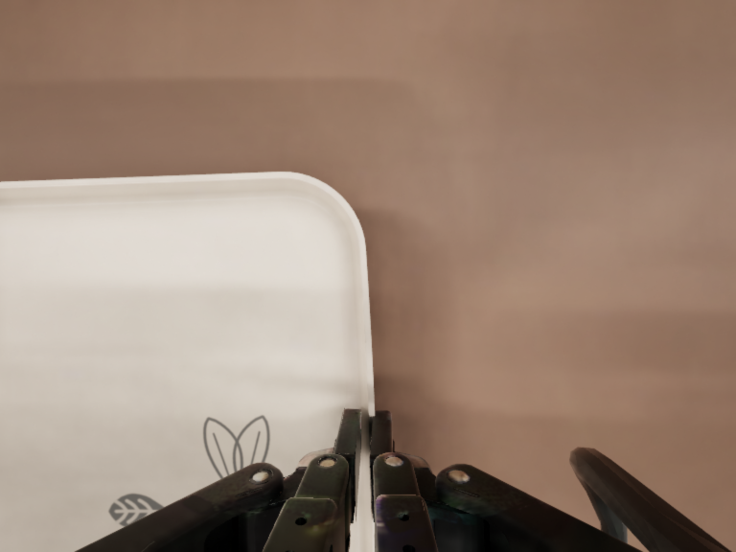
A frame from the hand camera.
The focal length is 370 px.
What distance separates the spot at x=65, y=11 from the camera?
Approximately 17.9 centimetres.

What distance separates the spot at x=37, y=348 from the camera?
Approximately 15.7 centimetres.

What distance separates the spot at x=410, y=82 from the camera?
Approximately 17.7 centimetres.

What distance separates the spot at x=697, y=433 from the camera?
Approximately 18.6 centimetres.

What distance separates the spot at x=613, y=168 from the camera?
Approximately 17.7 centimetres.

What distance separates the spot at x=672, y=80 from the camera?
Approximately 17.3 centimetres.

